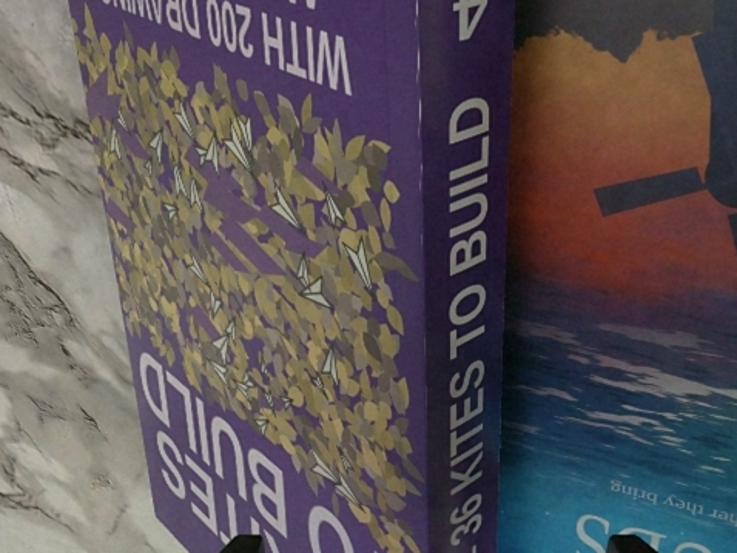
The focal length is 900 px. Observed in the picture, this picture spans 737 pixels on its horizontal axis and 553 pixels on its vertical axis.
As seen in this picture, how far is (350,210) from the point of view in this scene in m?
0.151

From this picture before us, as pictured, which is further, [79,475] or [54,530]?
[54,530]

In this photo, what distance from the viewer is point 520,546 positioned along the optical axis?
205 mm

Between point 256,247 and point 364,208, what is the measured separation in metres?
0.042

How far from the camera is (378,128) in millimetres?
137

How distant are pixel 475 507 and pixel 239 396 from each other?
0.219ft

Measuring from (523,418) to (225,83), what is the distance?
3.55 inches

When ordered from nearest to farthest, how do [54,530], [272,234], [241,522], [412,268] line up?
[412,268] → [272,234] → [241,522] → [54,530]

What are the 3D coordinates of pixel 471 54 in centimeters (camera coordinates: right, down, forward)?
(1.5, -3.2, 13.0)

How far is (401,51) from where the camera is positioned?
0.126 meters

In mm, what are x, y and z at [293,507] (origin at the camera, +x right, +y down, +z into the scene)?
(-18, 54, 214)

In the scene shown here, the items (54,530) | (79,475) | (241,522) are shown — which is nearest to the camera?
(241,522)

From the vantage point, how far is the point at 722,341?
16.1cm

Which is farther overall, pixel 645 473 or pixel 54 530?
pixel 54 530

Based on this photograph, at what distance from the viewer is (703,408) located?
0.556 feet

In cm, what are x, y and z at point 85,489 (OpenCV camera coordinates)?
(-10.9, 8.2, 35.1)

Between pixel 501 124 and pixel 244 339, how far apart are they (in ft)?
0.289

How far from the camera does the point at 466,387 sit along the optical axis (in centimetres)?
16.0

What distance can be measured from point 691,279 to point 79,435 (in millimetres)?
248

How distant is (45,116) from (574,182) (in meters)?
0.173

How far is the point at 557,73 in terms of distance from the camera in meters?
0.150

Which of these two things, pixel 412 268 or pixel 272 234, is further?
pixel 272 234

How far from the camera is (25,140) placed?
0.903 feet
